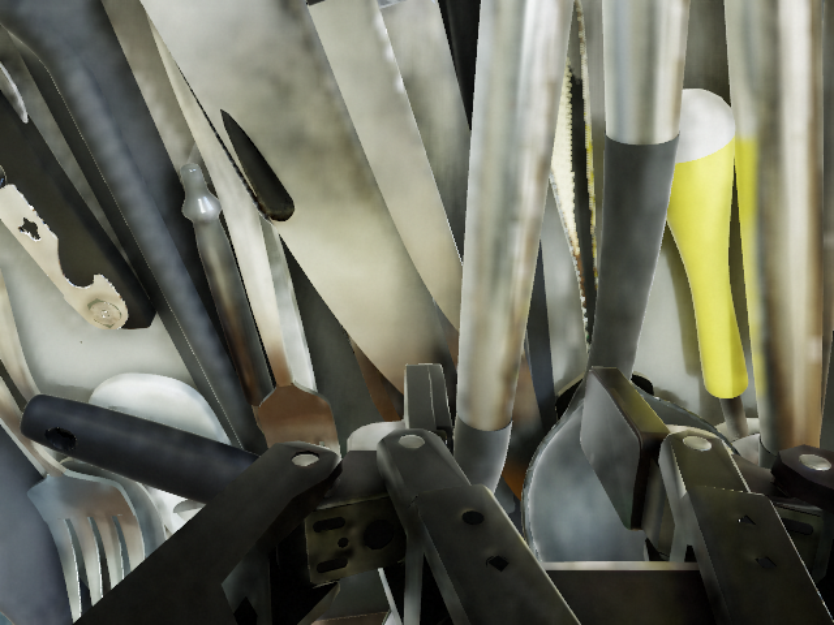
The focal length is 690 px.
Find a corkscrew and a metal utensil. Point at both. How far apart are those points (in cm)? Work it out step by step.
Corkscrew: at (51, 235), depth ≈ 20.8 cm
Metal utensil: at (209, 249), depth ≈ 21.2 cm
Difference in the image plane ≈ 4.7 cm
Depth difference = 21.2 - 20.8 = 0.4 cm
Straight-line distance = √(difference in the image plane² + depth difference²) = √(4.7² + 0.4²) = 4.7 cm
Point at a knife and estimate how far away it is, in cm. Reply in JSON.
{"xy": [353, 43], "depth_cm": 16.9}
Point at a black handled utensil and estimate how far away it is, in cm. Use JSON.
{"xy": [51, 425], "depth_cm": 24.5}
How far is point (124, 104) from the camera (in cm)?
19.2
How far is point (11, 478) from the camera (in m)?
0.279
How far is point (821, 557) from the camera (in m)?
0.119
